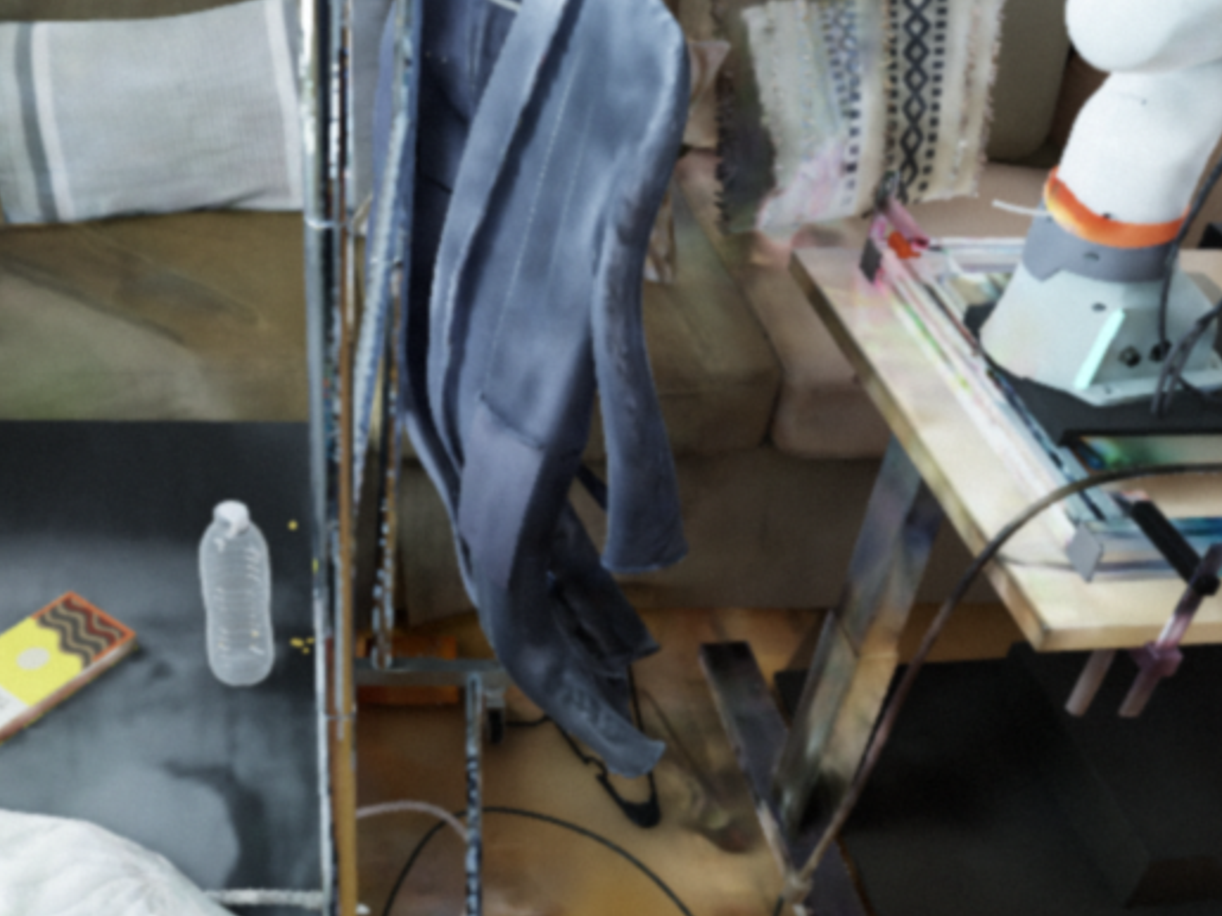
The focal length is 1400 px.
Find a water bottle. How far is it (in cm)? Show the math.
Pixel: (238, 615)
Endpoints: (206, 606), (270, 602)
Size in pixels = sqrt((270 - 206)**2 + (606 - 602)**2) = 64 px
Real size ~ 5.7 cm
Distance from the camera = focal length * real size / size in pixels = 1400 * 5.7 / 64 = 124.7 cm
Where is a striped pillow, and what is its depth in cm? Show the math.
Pixel: (138, 81)
Endpoints: (117, 21), (131, 215)
Size in pixels = sqrt((131 - 117)**2 + (215 - 21)**2) = 195 px
Real size ~ 27.1 cm
Distance from the camera = focal length * real size / size in pixels = 1400 * 27.1 / 195 = 194.6 cm
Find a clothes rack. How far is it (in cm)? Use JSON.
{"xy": [331, 281], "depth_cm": 71.3}
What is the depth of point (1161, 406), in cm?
124.9
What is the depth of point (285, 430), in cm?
166.7
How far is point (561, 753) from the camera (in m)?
1.92
